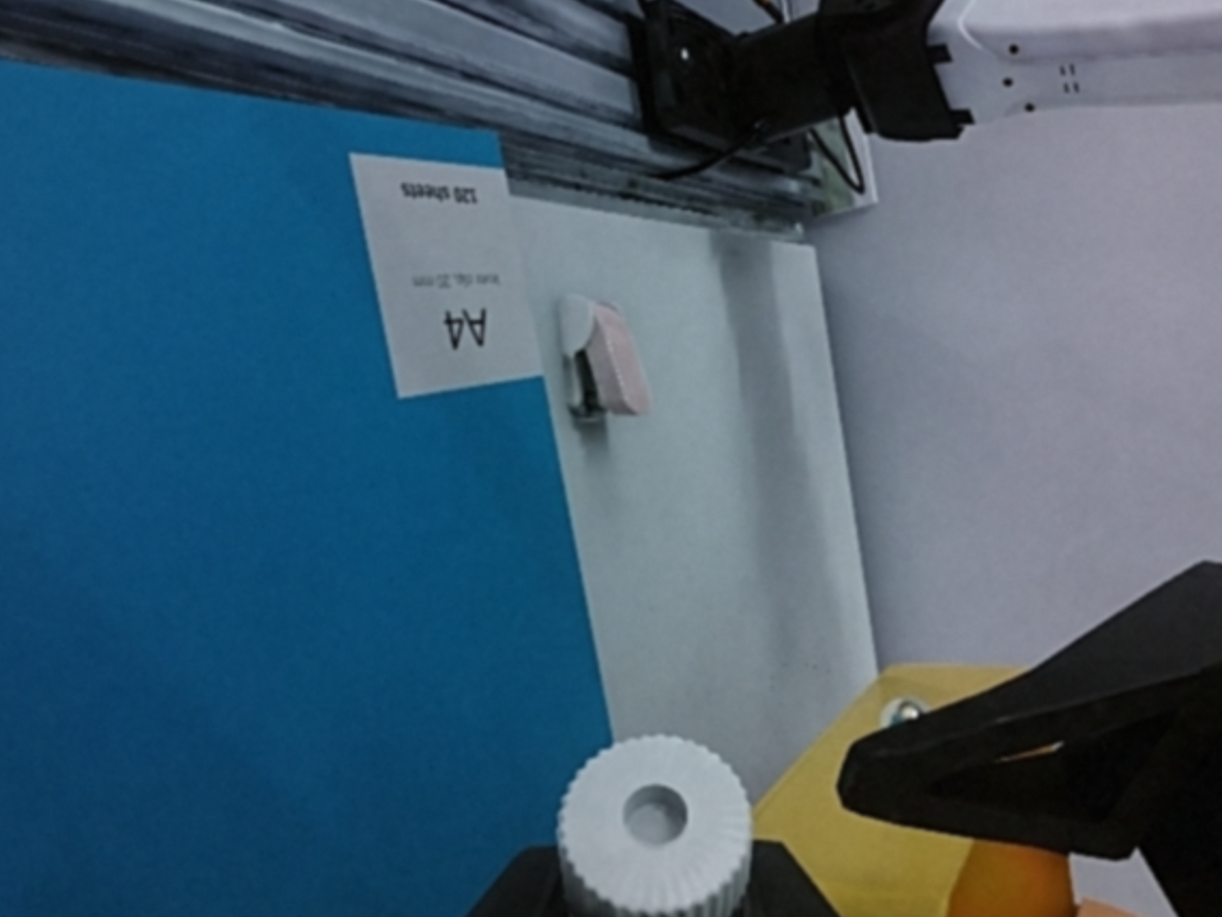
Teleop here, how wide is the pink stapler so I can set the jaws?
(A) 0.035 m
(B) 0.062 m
A
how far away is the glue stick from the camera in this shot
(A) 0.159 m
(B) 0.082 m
B
